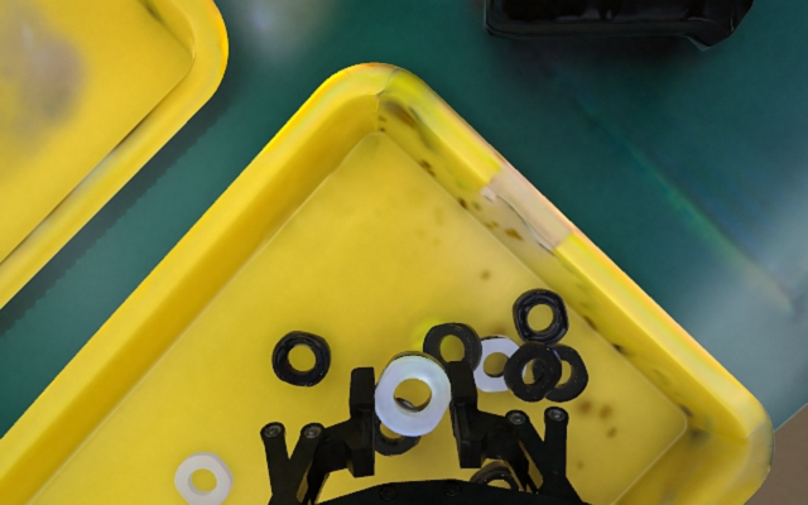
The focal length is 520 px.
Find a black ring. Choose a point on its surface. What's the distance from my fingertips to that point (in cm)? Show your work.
Where the fingertips would meet: at (412, 388), depth ≈ 18.4 cm
Black ring: at (317, 347), depth ≈ 24.1 cm
Ahead = object depth - fingertip depth = 24.1 - 18.4 = 5.7 cm
Right of the fingertips ≈ -4.3 cm
Down from the fingertips ≈ -0.4 cm
Total distance = sqrt(ahead^2 + right^2 + down^2) = sqrt(5.7^2 + (-4.3)^2 + (-0.4)^2) = 7.2 cm
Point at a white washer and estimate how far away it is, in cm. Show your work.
Position in the image: (206, 496)
Edges: (184, 460), (223, 499)
Size in the image = sqrt((223 - 184)^2 + (499 - 460)^2) = 55 px
Real size ≈ 2.7 cm
Depth = focal length * real size / size in the image = 520 * 2.7 / 55 = 25.5 cm
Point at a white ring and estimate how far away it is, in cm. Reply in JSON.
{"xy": [496, 346], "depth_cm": 24.2}
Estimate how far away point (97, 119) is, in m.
0.240
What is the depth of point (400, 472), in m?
0.256
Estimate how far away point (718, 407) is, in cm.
23.2
